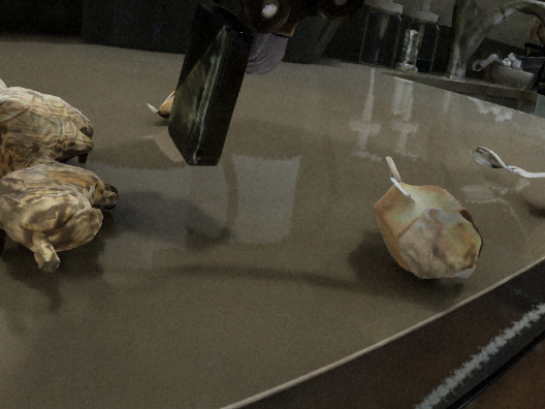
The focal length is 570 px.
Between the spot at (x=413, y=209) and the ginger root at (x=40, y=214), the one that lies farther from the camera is the spot at (x=413, y=209).
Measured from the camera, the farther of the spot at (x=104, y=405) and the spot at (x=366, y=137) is the spot at (x=366, y=137).
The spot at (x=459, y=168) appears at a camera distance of 27.0 cm.
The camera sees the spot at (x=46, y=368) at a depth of 7.9 cm.
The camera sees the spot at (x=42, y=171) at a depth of 11.3 cm.
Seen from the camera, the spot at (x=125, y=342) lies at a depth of 9.0 cm.
